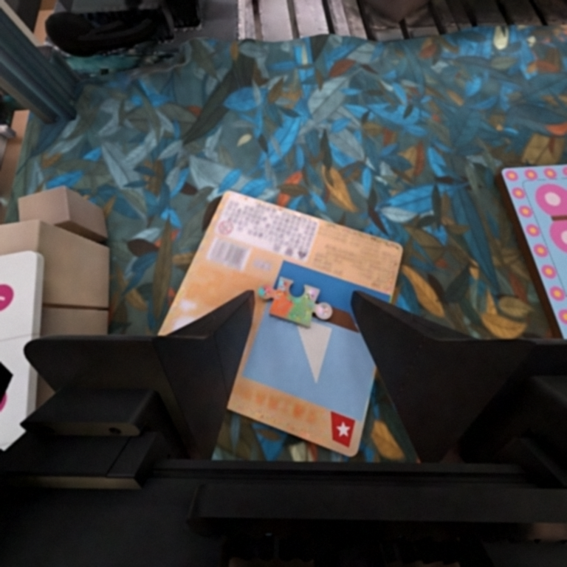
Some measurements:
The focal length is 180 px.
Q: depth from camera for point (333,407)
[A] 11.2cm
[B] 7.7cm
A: [A] 11.2cm
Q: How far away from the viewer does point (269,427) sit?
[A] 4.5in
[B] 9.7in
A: [A] 4.5in
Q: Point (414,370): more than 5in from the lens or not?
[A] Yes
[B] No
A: [B] No
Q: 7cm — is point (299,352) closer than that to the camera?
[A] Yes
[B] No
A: [B] No
